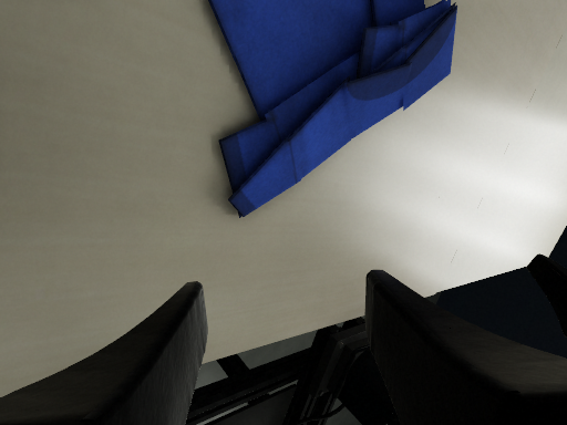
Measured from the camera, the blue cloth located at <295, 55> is 0.29 meters away.
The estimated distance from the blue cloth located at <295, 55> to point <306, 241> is 0.21 meters.
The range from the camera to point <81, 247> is 0.25 meters.
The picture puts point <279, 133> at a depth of 0.30 meters.
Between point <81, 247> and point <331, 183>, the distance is 0.26 meters.
